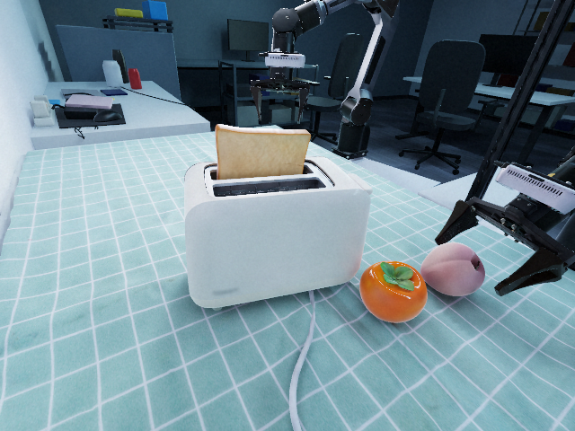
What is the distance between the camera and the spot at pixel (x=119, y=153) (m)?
0.795
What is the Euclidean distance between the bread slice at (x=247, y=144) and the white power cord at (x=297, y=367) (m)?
0.243
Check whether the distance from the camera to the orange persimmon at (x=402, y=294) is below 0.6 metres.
Yes.
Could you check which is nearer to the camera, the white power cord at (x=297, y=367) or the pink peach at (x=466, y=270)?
white power cord
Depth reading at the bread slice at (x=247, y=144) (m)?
0.326
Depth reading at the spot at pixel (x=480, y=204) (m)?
0.435
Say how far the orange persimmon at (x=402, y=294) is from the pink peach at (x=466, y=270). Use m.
0.109
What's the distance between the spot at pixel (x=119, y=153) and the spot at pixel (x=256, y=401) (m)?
0.761
